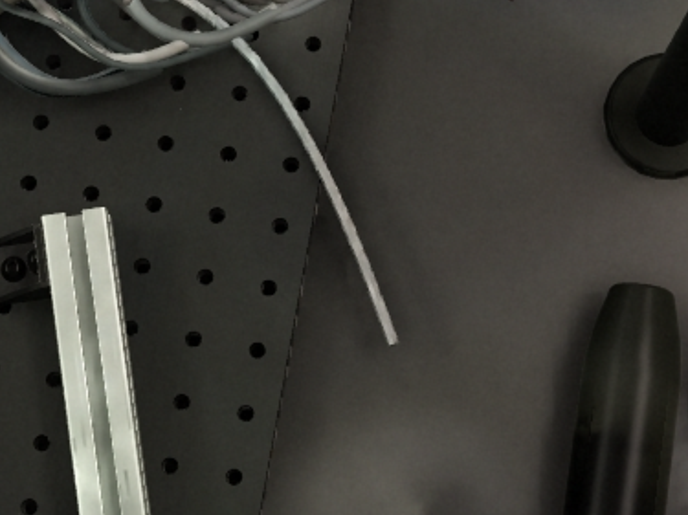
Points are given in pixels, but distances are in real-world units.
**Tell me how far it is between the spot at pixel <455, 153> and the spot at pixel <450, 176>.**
approximately 1.0cm

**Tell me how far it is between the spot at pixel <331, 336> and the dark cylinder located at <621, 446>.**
approximately 12.6cm

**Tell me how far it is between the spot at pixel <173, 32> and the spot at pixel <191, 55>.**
approximately 1.3cm

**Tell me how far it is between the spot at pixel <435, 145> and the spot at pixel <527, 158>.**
approximately 3.8cm

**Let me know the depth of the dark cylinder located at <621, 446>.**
approximately 85.5cm

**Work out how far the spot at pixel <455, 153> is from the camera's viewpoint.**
approximately 91.6cm

